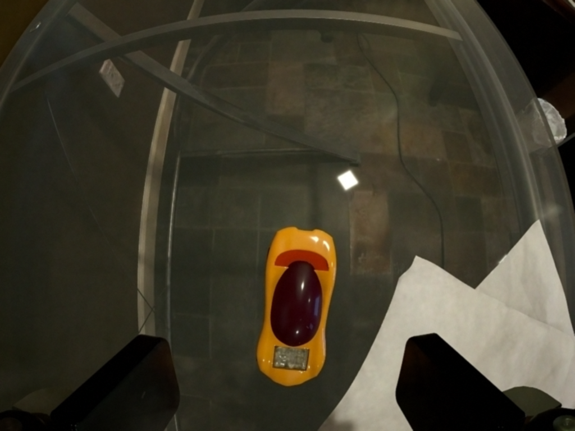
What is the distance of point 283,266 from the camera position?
4.45 inches

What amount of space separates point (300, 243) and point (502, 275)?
0.131 metres

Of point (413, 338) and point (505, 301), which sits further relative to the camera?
point (505, 301)

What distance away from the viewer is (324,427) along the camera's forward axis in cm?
10.7

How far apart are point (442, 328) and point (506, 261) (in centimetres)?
6.5

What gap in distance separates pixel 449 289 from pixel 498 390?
0.108 meters

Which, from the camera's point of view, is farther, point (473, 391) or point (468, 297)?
point (468, 297)

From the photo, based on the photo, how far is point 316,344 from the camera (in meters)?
0.106

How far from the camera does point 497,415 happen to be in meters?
0.022

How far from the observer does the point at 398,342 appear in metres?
0.113

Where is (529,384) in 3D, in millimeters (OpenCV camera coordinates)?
(161, 112, 99)

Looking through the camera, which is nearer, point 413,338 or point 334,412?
point 413,338

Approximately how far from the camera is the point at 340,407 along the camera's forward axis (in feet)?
0.352

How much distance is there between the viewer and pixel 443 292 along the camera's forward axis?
12.1 centimetres

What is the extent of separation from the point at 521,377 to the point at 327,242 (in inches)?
6.47

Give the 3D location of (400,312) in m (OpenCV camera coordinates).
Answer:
(0.056, 0.048, 0.118)

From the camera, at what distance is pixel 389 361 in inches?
4.37
